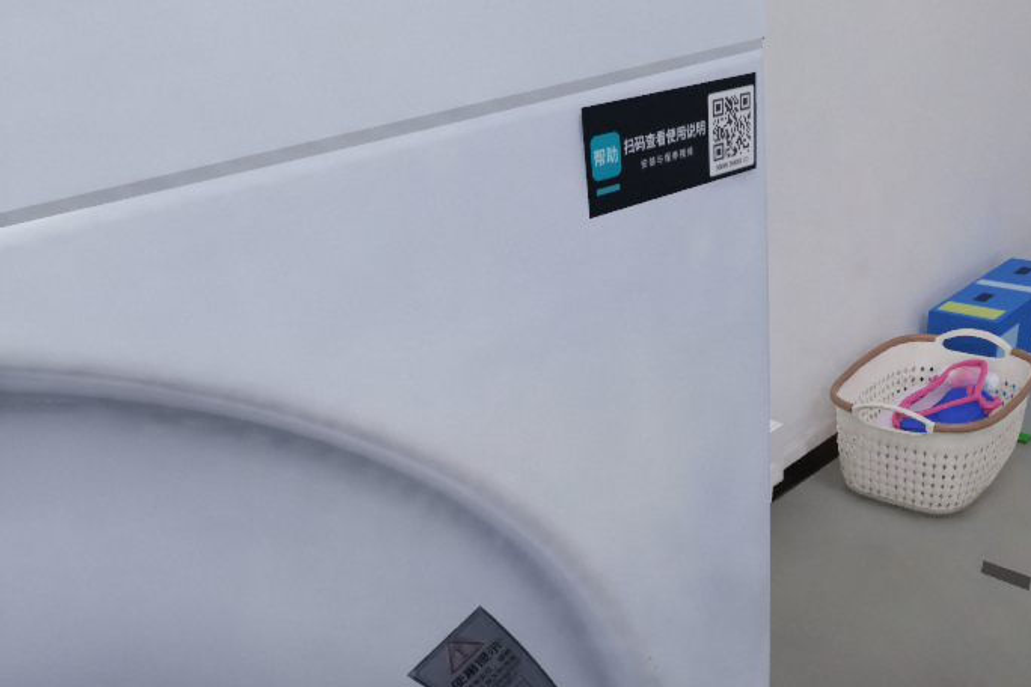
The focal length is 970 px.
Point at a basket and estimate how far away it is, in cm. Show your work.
Position in the image: (1007, 428)
Edge pixels: (833, 381), (1015, 444)
Apparent size = √((1015 − 833)² + (444 − 381)²) = 193 px
Actual size ≈ 26.7 cm
Distance from the camera = focal length × actual size ÷ apparent size = 970 × 26.7 ÷ 193 = 134.2 cm
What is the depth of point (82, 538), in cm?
18.7
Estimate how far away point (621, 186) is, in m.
0.237
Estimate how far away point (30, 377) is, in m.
0.161
